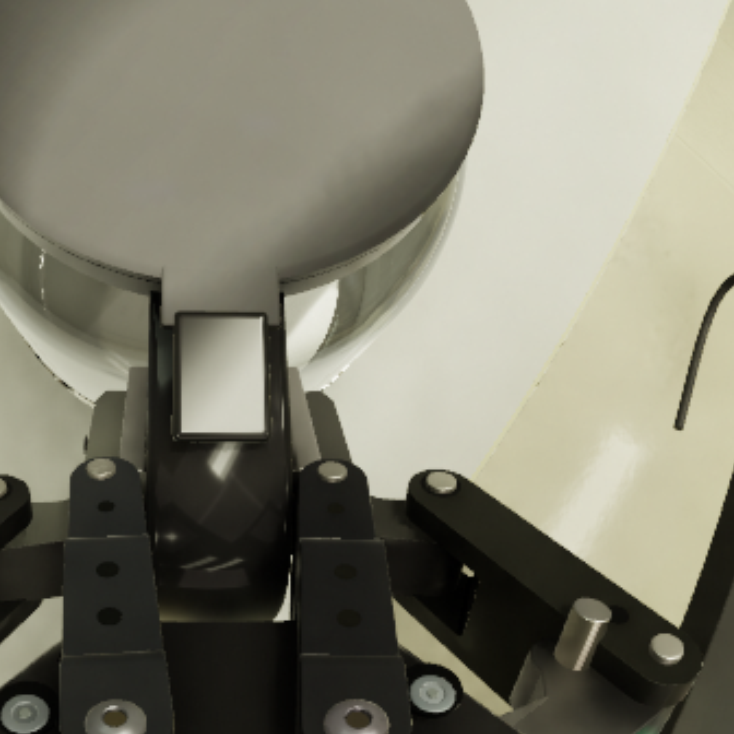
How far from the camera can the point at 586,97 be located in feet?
1.16

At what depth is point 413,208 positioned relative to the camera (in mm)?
141

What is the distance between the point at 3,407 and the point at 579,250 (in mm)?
265

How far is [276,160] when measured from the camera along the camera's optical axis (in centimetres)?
13.5

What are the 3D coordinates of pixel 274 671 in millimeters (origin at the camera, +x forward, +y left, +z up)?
(89, 10, -39)

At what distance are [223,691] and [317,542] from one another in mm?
26

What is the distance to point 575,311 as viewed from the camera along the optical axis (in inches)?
13.10

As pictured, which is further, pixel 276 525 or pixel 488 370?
pixel 488 370

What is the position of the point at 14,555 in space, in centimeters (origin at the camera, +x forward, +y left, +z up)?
(10.9, 5.6, -3.2)

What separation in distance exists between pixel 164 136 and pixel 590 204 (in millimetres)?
262

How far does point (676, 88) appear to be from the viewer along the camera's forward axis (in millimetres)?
371

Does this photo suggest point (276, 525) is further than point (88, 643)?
Yes

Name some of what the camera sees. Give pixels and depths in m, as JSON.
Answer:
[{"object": "coffee pot", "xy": [254, 60], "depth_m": 0.139}]

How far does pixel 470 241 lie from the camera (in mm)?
325

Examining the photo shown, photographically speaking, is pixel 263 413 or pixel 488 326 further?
pixel 488 326

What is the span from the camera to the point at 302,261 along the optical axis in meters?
0.13

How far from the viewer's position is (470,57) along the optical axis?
15.4cm

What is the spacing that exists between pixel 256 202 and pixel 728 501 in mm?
198
